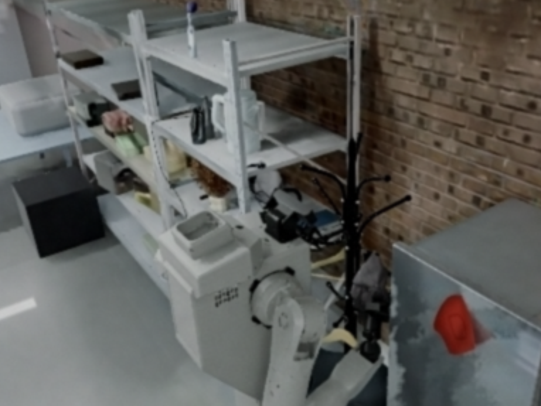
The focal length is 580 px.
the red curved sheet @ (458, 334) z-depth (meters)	1.59
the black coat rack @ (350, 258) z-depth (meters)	2.10
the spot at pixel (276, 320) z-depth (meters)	1.54
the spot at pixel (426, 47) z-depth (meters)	2.20
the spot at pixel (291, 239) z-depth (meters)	1.67
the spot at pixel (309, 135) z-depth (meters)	2.73
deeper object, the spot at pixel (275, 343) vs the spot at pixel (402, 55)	spot at pixel (402, 55)
